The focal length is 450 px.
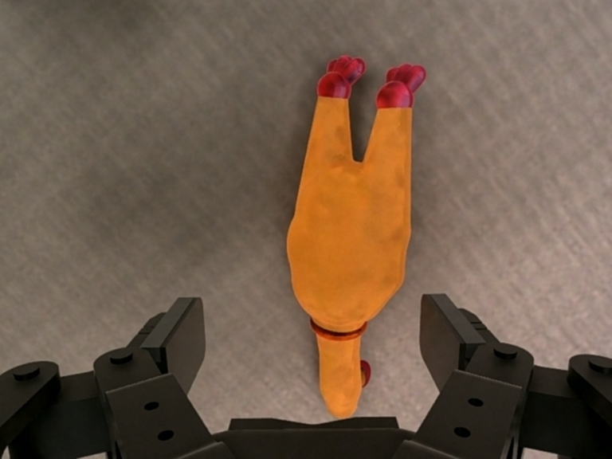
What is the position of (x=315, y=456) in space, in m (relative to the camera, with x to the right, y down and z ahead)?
(0.001, 0.037, 0.073)

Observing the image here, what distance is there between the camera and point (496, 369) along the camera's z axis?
0.096 metres

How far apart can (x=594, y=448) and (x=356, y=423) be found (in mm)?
54

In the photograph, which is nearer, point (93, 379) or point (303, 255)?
point (93, 379)

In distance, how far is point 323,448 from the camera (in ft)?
0.246

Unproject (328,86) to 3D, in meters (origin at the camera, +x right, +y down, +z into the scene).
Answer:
(0.008, -0.052, 0.164)

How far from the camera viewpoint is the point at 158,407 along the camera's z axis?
3.02 inches

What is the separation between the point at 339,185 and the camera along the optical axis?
15.5cm

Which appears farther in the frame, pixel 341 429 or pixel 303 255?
pixel 303 255

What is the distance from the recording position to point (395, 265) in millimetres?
160

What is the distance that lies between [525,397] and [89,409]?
91 millimetres

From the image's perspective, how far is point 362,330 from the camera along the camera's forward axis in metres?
0.181

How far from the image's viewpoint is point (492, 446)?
66 mm

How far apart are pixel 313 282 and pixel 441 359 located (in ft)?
0.174

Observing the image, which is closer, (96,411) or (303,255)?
(96,411)

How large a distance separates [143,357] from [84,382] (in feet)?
0.047

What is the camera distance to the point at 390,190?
152 millimetres
